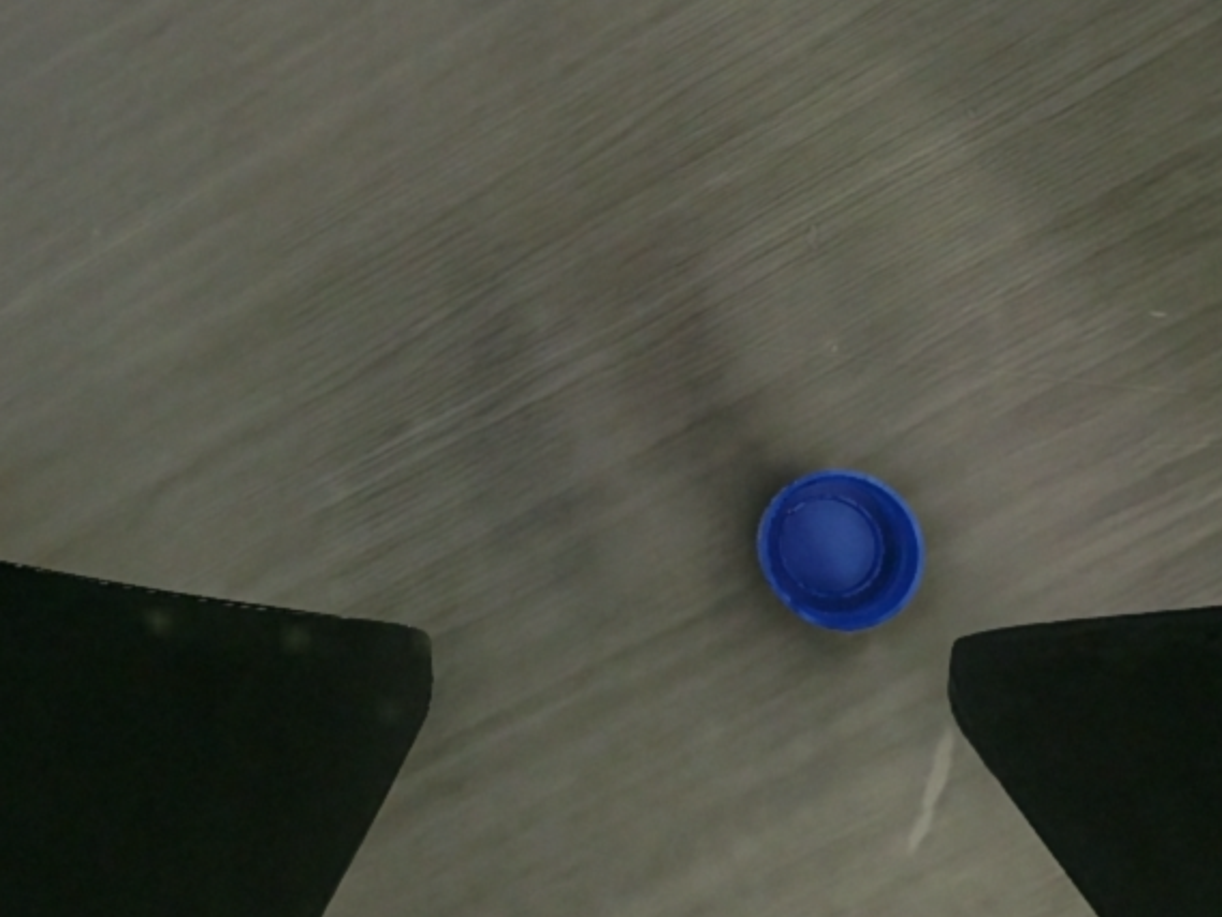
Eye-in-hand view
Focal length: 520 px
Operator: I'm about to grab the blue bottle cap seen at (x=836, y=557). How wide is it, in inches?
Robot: 1.2in
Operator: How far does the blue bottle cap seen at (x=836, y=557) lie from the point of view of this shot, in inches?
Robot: 4.4in
